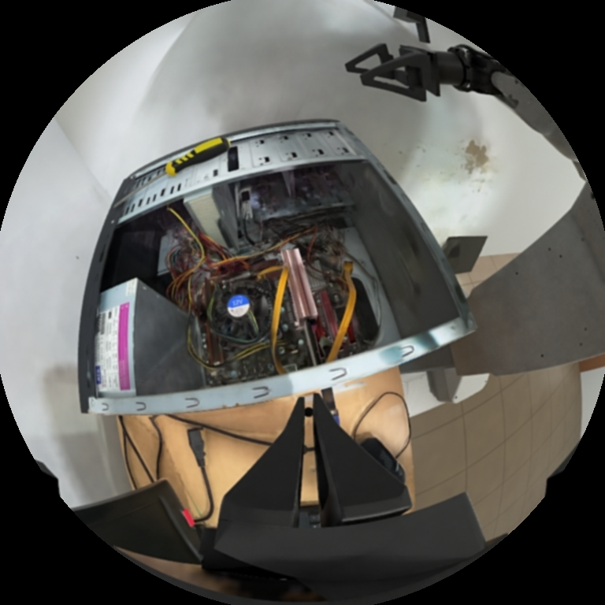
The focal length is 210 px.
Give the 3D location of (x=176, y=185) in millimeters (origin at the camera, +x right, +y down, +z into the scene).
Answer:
(-182, -169, 240)

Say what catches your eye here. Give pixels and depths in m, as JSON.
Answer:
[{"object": "yellow cable", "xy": [279, 300], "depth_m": 0.228}, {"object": "black power cord", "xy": [200, 447], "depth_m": 0.246}, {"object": "dark grey panel", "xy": [462, 261], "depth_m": 1.099}, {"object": "black cable", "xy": [246, 439], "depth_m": 0.251}]

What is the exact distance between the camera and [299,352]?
298 millimetres

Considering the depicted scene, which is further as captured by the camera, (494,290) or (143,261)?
(143,261)

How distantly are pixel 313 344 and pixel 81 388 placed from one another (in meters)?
0.276

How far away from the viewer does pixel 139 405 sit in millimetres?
130

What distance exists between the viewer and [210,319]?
0.929 ft

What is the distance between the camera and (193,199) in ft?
0.748

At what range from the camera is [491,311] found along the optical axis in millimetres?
281

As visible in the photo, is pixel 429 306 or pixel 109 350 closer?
pixel 109 350

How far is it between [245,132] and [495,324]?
54.6 cm

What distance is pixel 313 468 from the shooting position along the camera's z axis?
0.248 meters

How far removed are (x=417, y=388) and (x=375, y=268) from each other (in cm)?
66.0

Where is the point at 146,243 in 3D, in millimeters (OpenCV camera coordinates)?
(-302, -114, 329)

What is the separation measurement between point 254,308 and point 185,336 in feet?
0.377

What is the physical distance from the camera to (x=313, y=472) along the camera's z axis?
0.804 feet

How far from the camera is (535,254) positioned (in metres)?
0.169

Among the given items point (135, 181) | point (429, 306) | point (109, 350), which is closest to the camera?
point (109, 350)
